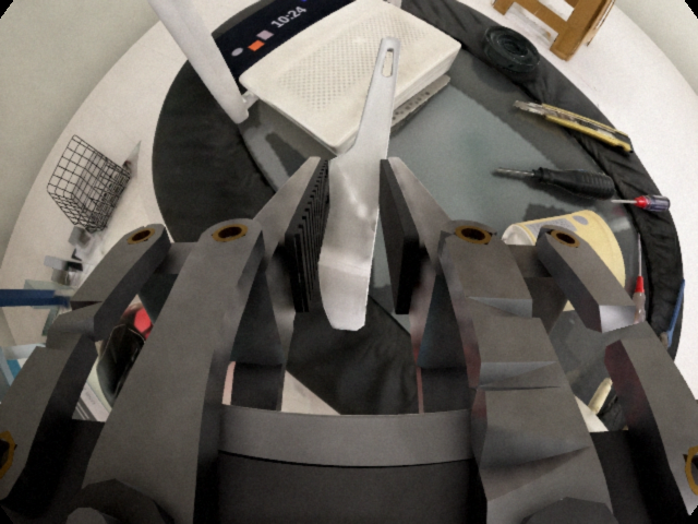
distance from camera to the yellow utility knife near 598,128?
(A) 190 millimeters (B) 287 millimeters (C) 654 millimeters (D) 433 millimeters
(A)
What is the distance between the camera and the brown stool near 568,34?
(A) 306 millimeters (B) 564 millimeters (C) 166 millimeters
(B)
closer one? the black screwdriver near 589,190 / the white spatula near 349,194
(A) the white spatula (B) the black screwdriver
(A)
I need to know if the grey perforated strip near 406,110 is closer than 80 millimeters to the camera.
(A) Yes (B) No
(B)
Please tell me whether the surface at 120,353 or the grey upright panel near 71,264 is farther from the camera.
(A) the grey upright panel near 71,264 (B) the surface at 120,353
(A)
